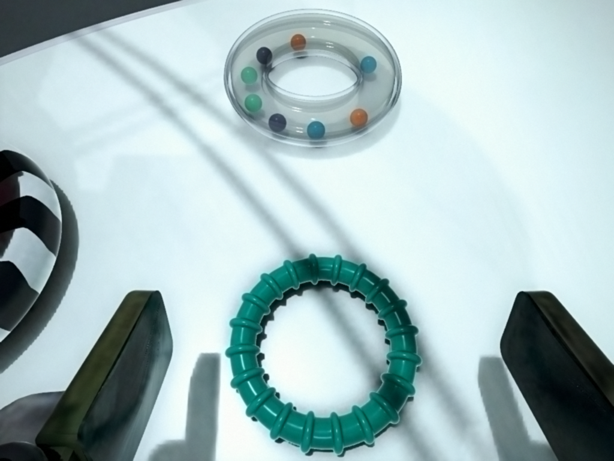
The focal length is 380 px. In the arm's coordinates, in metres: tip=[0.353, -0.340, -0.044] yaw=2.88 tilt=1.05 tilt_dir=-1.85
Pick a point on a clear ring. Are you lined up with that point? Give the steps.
Clear ring: pixel (376, 51)
Going straight down, the gripper lands at: (325, 318)
Gap right in the picture ≈ 0.024 m
Gap up in the picture ≈ 0.117 m
Picture right, in the arm's axes = (cos(yaw), sin(yaw)) = (cos(2.88), sin(2.88)) = (-0.966, 0.259)
Picture up, in the arm's axes = (-sin(yaw), cos(yaw)) = (-0.259, -0.966)
Move = gap right × picture right + gap up × picture up = 0.024 × (-0.966, 0.259) + 0.117 × (-0.259, -0.966) = (-0.053, -0.107) m
New position = tip + move = (0.353, -0.340) + (-0.053, -0.107) = (0.300, -0.447) m
Distance to move = √((-0.053)² + (-0.107)²) = 0.119 m
Lined up (within 0.02 m)? 0.119 ≥ 0.02, so no
